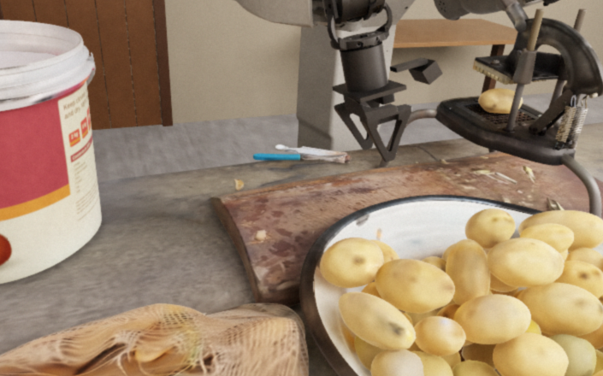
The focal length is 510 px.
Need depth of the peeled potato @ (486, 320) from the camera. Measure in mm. 496 mm
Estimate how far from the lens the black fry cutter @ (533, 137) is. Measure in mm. 837 mm
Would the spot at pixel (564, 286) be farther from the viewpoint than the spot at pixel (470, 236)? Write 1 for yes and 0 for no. 0
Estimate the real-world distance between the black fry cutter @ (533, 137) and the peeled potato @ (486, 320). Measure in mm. 451 mm
